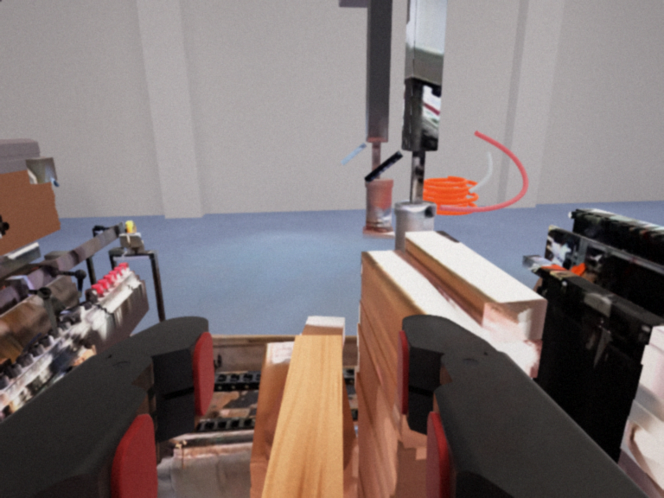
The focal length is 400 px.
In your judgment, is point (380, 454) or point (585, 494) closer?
point (585, 494)

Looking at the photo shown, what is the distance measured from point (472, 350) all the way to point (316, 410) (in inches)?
5.59

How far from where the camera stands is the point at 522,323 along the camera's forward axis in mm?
262

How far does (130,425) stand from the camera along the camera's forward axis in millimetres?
115

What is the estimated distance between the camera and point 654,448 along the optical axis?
20.44 inches

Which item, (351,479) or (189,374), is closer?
(189,374)

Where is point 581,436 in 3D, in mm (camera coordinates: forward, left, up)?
(103, -64, -48)

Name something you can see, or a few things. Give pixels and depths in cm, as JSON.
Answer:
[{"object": "machine", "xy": [12, 259], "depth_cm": 90.0}, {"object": "light wooden plank", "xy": [305, 434], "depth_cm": 24.8}]

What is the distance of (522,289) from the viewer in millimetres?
277

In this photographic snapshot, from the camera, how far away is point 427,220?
2.006ft

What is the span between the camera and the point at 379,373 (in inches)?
13.57

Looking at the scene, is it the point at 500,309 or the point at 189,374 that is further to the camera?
the point at 500,309

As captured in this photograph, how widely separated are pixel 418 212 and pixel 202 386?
47.7 centimetres

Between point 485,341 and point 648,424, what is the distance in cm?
53.7

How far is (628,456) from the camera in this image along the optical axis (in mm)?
562

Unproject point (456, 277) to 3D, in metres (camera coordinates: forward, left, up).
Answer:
(0.300, -0.093, -0.022)

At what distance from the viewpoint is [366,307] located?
15.97 inches
